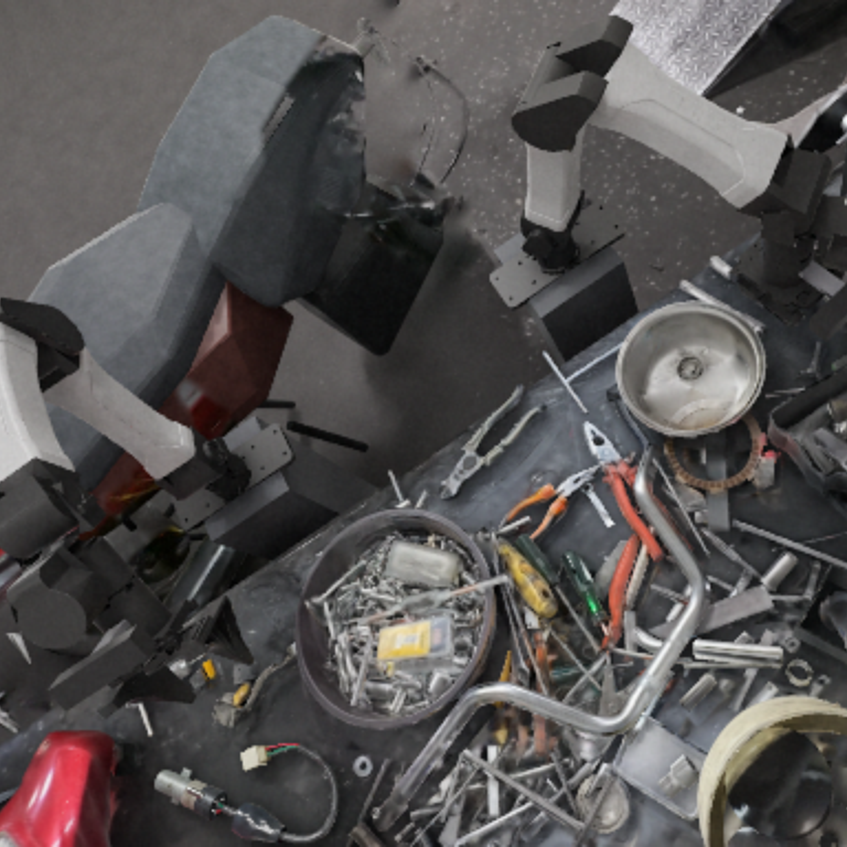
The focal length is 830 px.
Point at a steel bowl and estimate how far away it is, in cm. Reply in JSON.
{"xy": [700, 329], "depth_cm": 105.9}
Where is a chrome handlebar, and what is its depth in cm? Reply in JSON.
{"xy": [645, 486], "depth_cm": 101.0}
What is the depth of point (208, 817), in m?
1.06
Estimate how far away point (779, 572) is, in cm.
96.4
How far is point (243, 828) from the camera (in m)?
1.03
